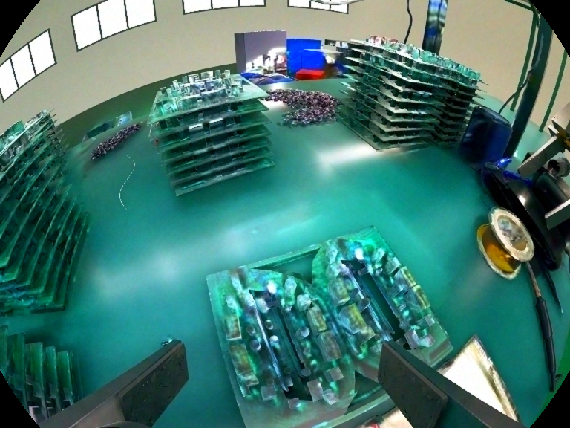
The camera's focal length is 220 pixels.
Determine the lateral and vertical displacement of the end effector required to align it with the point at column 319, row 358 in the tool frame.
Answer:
Right: 2.7 centimetres and down: 2.5 centimetres
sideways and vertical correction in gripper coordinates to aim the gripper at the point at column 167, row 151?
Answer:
Left: 16.0 centimetres and up: 18.4 centimetres
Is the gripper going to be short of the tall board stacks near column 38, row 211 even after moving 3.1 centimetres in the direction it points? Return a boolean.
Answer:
True
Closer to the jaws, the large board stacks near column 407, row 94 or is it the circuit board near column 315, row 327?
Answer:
The circuit board
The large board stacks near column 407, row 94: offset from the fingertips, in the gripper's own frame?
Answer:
Right: 21.0 centimetres, up: 30.7 centimetres and forward: 17.6 centimetres
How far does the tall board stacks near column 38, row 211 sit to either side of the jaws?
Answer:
Left: 32.0 centimetres
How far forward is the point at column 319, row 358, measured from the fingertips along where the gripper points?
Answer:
5.8 centimetres
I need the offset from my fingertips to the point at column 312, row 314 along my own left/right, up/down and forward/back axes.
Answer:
Right: 2.1 centimetres, up: 1.0 centimetres and forward: 6.2 centimetres
